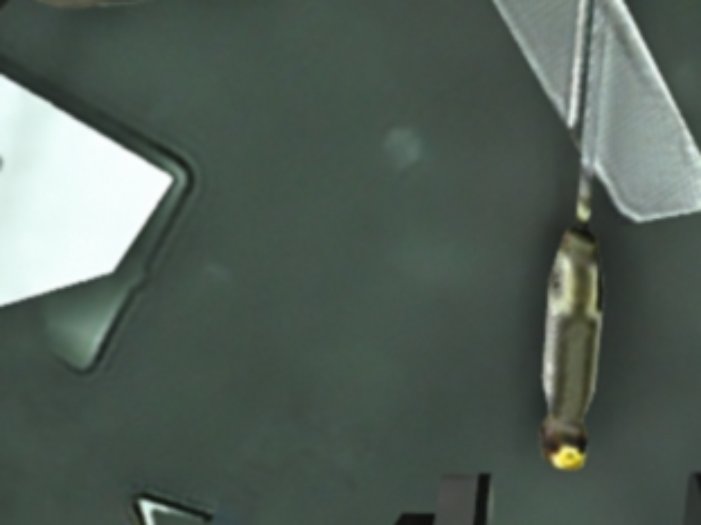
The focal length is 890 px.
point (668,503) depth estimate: 7.2 in
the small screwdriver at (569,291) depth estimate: 5.9 in
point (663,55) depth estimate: 5.4 in
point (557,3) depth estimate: 5.3 in
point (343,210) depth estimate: 6.4 in
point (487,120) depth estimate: 5.9 in
